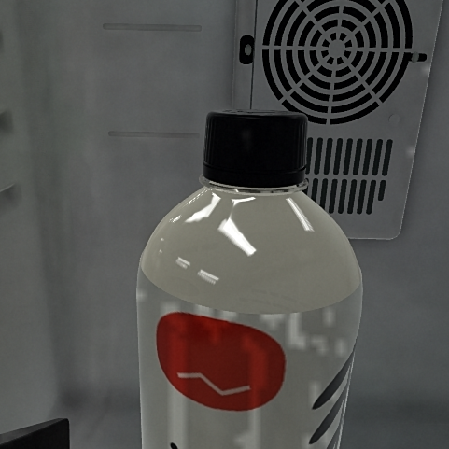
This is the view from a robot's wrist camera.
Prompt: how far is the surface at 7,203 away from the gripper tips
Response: around 184mm

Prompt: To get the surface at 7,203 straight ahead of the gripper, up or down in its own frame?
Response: up

